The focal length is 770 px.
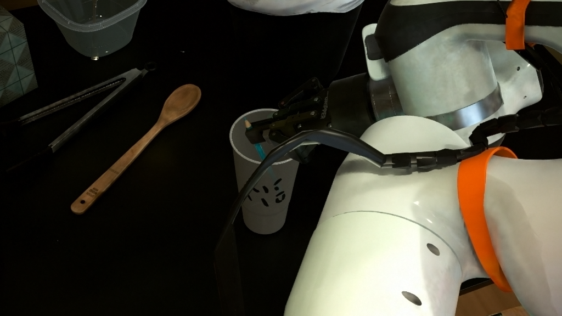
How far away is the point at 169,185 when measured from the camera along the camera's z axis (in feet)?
3.74

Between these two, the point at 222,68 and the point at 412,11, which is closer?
the point at 412,11

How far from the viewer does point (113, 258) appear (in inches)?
41.36

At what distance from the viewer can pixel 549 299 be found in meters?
0.44

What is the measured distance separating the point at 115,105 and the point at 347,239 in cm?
81.3

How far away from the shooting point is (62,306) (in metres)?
1.00

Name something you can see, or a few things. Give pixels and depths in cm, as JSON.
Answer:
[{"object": "wooden spoon", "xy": [183, 107], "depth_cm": 123.9}]

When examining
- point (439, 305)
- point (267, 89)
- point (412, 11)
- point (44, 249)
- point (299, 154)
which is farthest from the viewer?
point (267, 89)

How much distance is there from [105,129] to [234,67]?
0.819 ft

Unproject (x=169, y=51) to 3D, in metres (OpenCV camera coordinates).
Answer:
(-0.192, -0.184, 1.338)

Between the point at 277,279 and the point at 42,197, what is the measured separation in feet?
1.19

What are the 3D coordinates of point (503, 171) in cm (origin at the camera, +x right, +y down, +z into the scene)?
(13.8, 0.9, 48.2)

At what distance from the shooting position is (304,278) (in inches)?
19.85

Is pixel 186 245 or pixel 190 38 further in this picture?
pixel 190 38

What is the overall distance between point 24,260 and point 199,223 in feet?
0.79

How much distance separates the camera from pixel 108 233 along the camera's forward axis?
3.532 feet

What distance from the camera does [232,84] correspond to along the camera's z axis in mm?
1292

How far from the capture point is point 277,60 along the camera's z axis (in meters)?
1.22
